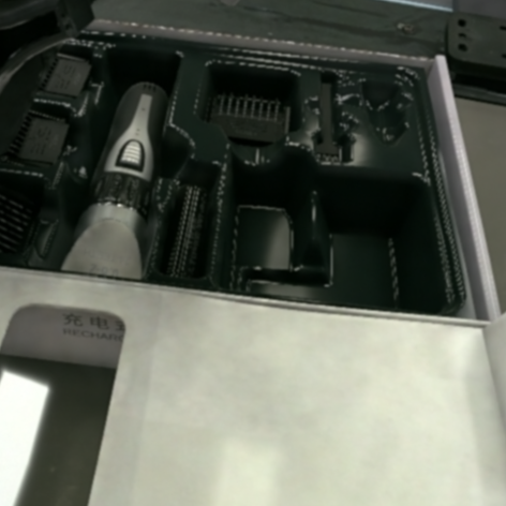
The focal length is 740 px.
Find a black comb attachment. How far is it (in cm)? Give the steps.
Pixel: (234, 129)
Opposite edges: (205, 112), (289, 122)
Span in the image = sqrt((289 - 205)^2 + (122 - 112)^2) = 85 px
Actual span: about 4.7 cm
Distance = focal length * actual span / span in the image = 740 * 4.7 / 85 = 40.9 cm
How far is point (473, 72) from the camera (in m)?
0.520
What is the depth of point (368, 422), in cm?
26.5
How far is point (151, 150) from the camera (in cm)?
38.9
